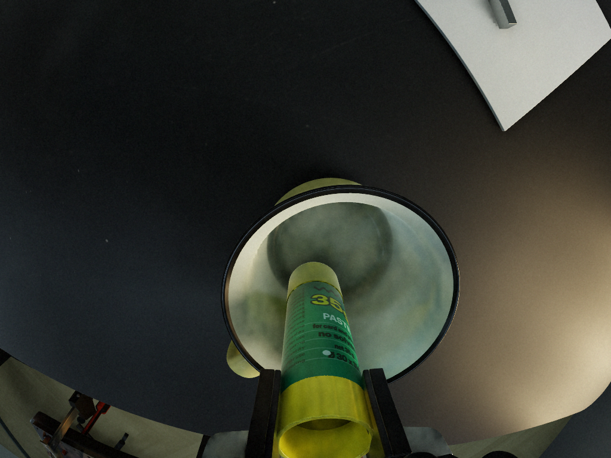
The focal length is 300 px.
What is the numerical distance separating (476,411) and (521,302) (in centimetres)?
14.1

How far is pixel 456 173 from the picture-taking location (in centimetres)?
18.1

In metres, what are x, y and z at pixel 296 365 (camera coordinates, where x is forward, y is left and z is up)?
(0.091, 0.003, -0.045)

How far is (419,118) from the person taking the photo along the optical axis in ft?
0.565

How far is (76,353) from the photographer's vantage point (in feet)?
0.750

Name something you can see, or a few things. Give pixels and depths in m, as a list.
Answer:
- green glue stick (308, 376): 0.083 m

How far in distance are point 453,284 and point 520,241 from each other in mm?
140

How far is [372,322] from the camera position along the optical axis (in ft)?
0.522

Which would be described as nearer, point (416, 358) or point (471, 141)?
point (416, 358)

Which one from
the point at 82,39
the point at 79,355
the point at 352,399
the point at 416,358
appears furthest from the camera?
the point at 79,355

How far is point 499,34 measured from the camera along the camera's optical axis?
0.148 meters

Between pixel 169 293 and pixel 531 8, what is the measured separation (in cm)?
36.3

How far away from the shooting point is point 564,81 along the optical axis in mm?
158

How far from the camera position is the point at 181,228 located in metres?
0.192

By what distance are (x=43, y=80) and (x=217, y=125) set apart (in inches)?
6.91

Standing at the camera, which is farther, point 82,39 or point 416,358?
point 82,39

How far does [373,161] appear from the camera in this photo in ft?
0.591

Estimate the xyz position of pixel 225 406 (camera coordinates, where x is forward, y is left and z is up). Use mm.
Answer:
(238, 74, -166)
